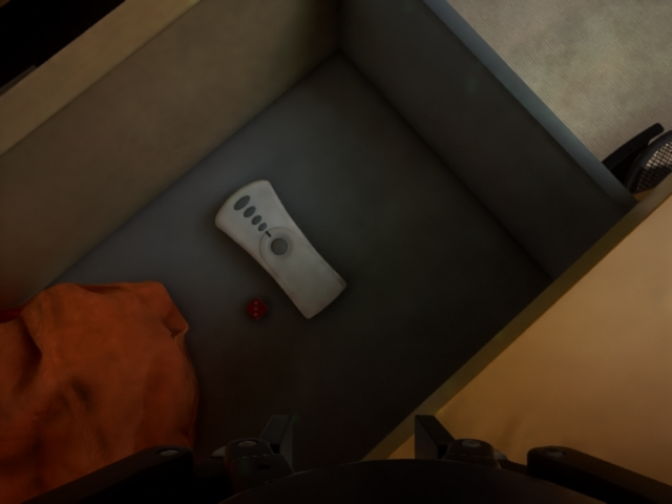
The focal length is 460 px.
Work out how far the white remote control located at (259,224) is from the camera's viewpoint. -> approx. 40.3 cm
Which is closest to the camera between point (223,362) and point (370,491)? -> point (370,491)
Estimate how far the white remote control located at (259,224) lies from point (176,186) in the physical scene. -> approx. 10.2 cm
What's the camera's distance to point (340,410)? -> approx. 41.9 cm
